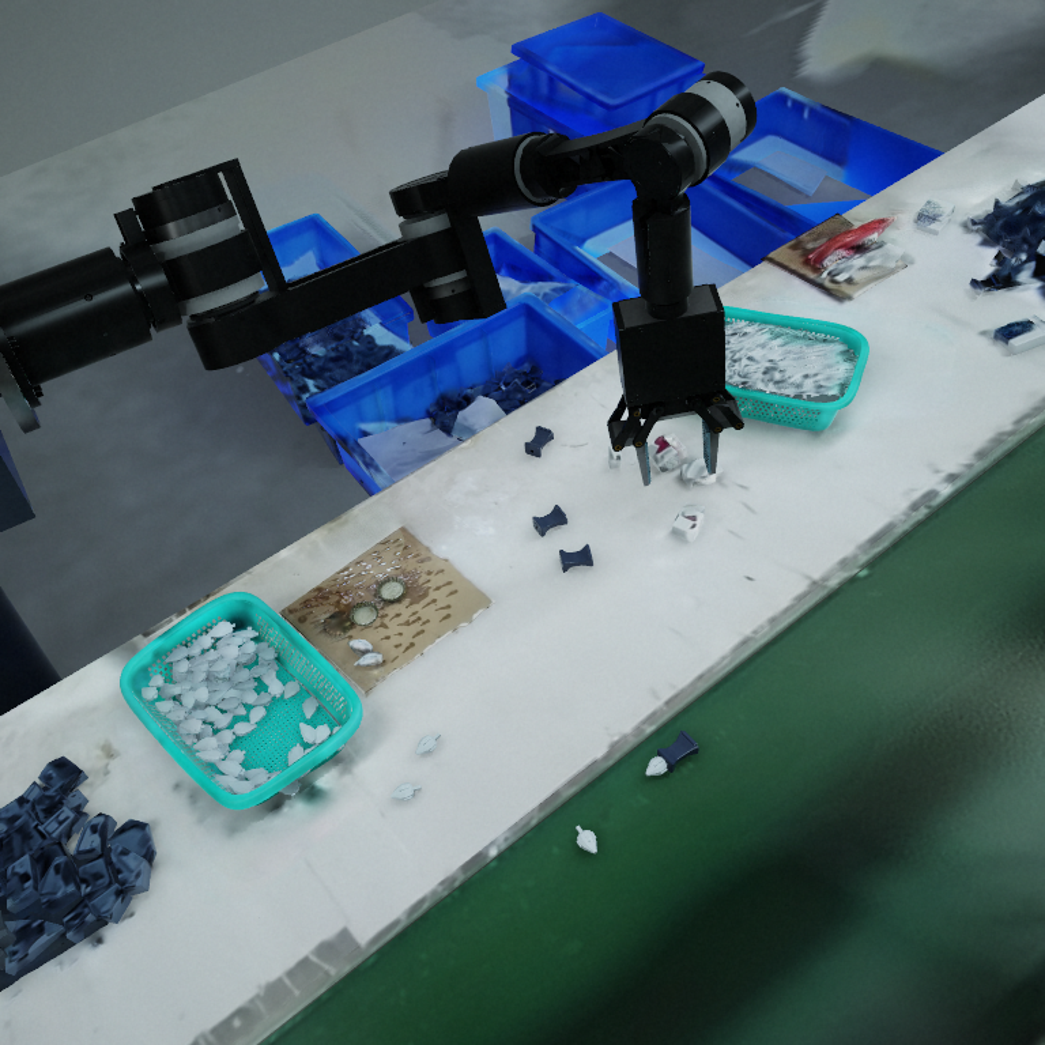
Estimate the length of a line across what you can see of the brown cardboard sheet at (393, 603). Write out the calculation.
Actual span: about 17.3 cm
Edges: (322, 654), (454, 561)
Apparent span = sqrt((454 - 322)^2 + (654 - 561)^2) = 161 px
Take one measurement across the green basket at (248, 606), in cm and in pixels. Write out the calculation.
Actual span: about 16.2 cm
Edges: (173, 759), (307, 642)
Apparent span = sqrt((307 - 173)^2 + (759 - 642)^2) = 178 px
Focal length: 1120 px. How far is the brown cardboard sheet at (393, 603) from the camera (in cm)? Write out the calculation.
Depth = focal length * actual span / apparent span = 1120 * 17.3 / 161 = 120.3 cm
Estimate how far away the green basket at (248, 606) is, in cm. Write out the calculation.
Depth = focal length * actual span / apparent span = 1120 * 16.2 / 178 = 101.9 cm
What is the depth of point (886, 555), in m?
1.184
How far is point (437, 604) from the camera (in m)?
1.171
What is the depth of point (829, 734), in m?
1.046
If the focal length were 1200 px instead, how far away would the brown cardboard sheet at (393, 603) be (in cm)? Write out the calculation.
Depth = focal length * actual span / apparent span = 1200 * 17.3 / 161 = 128.9 cm
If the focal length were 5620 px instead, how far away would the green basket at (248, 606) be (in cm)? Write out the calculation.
Depth = focal length * actual span / apparent span = 5620 * 16.2 / 178 = 511.5 cm
